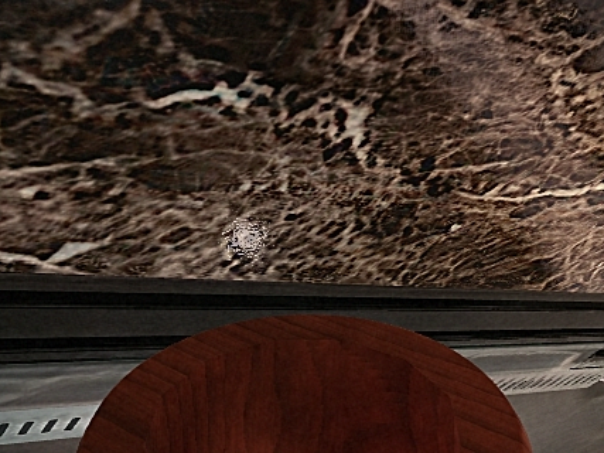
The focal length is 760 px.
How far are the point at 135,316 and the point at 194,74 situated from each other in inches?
4.67

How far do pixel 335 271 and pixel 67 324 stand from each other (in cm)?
10.1

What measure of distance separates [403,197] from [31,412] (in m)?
0.177

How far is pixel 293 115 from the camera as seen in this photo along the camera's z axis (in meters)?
0.210

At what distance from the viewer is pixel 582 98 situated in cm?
24.8

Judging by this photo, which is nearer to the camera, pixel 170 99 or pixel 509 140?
pixel 170 99

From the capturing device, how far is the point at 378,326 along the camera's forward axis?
0.390 feet

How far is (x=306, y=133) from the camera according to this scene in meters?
0.218

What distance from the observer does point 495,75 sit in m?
0.223

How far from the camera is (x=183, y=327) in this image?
0.966ft

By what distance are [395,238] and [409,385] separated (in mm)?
179

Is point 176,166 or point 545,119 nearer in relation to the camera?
point 176,166

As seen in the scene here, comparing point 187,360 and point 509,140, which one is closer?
point 187,360

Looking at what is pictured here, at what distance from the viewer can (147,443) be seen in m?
0.097

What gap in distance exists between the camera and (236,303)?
0.971 ft

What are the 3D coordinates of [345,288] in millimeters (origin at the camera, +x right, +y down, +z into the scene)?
(18, 25, 310)

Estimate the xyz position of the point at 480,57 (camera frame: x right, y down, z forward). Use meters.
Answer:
(0.050, -0.048, 0.214)

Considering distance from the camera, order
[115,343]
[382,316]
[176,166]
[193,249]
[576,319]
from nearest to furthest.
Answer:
[176,166] < [193,249] < [115,343] < [382,316] < [576,319]

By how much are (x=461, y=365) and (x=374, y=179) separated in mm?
145

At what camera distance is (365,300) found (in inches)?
13.45

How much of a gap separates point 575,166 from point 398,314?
4.28 inches

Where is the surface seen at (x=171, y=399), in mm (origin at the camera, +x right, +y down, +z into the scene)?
(-18, 24, 106)

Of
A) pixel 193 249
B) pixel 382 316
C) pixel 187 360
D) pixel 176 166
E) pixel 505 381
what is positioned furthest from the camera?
pixel 505 381
